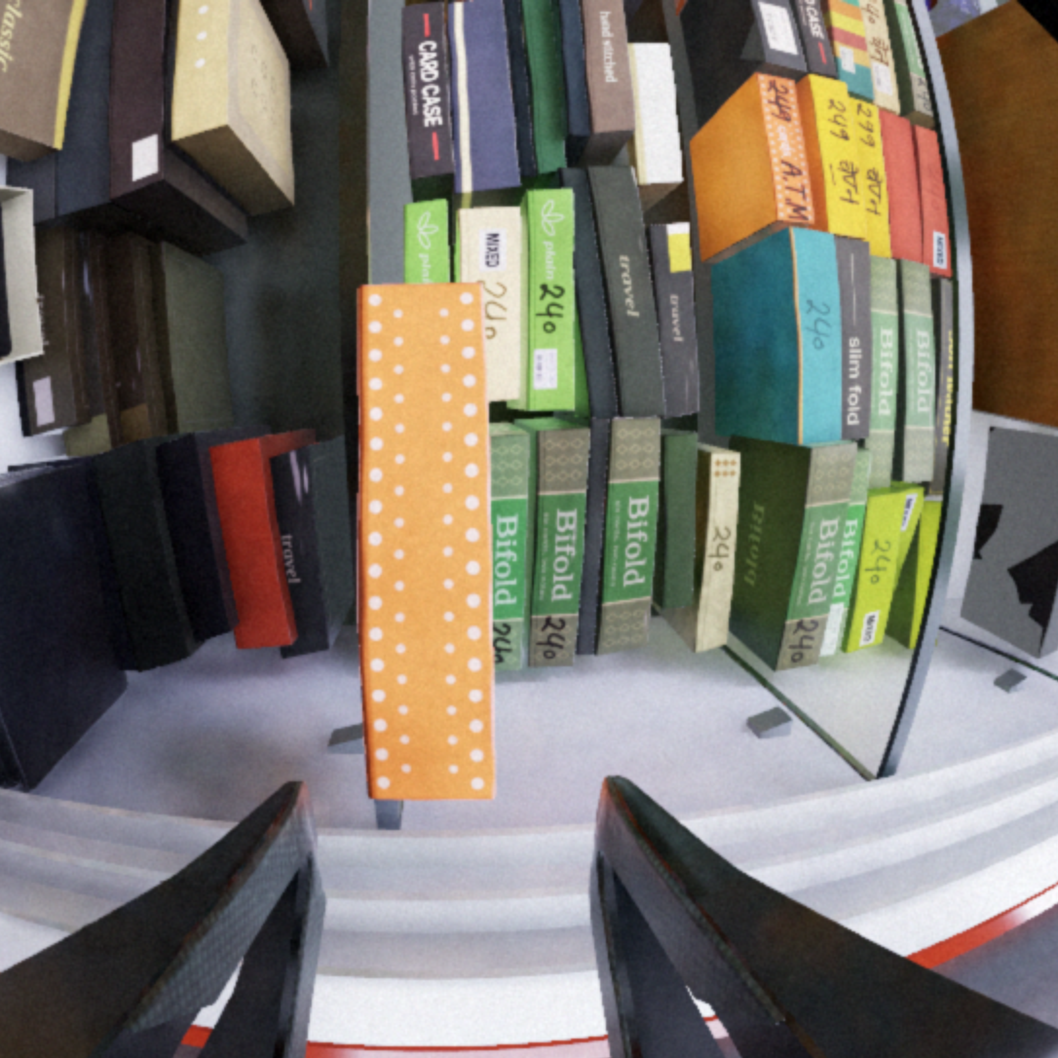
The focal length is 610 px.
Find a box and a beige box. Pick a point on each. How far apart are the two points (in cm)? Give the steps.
Box: at (437, 377), depth ≈ 12.6 cm
Beige box: at (223, 108), depth ≈ 21.8 cm
Difference across the image ≈ 20.3 cm
Depth difference = 21.8 − 12.6 = 9.2 cm
Distance = √(difference across the image² + depth difference²) = √(20.3² + 9.2²) = 22.3 cm
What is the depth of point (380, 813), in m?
0.20
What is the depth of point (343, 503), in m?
0.41
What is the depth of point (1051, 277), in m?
0.22
